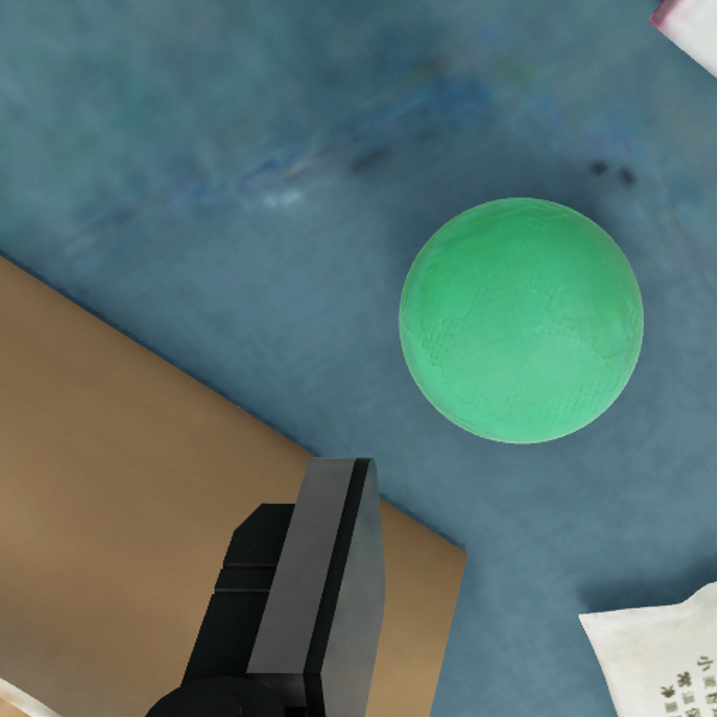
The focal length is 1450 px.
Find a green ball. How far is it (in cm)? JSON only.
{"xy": [528, 297], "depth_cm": 34.2}
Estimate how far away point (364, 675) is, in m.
0.15
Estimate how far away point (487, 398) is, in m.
0.35
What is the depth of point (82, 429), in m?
0.36
